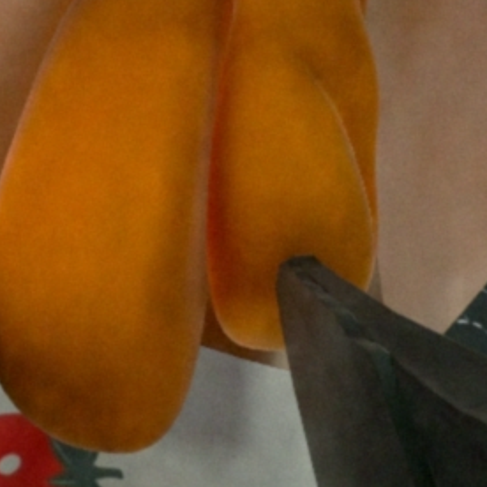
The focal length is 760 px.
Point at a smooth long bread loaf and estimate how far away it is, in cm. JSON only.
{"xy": [99, 348], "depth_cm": 10.9}
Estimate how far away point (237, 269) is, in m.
0.148
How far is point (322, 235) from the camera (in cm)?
14.2
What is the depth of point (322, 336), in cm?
11.6
